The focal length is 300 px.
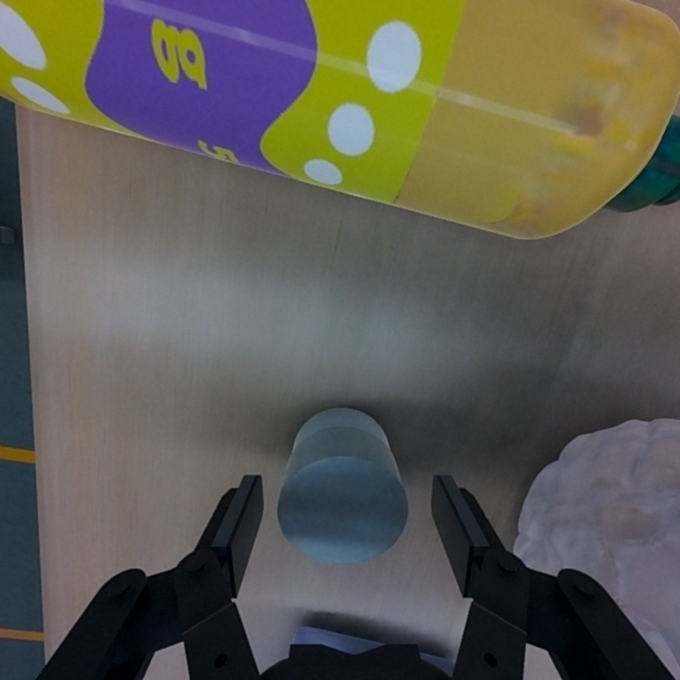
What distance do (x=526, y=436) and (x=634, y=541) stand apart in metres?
0.06

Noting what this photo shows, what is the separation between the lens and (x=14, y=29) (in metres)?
0.07

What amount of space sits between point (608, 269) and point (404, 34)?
0.14 metres

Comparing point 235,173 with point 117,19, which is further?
point 235,173

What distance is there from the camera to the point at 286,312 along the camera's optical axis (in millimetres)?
146

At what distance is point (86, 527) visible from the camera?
175 mm

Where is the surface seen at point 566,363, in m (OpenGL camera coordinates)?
(0.117, -0.012, -0.154)

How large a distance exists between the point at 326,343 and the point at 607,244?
141 mm

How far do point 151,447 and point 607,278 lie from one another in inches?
9.83

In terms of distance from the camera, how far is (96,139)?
127 mm

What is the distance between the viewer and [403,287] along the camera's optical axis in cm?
14.4

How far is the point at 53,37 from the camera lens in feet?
0.24

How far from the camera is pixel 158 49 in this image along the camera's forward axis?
72mm

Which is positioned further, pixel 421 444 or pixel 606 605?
pixel 421 444

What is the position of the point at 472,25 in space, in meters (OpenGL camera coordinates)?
(0.030, 0.071, -0.067)

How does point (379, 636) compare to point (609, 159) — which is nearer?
point (609, 159)

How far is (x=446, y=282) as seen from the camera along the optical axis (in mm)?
143
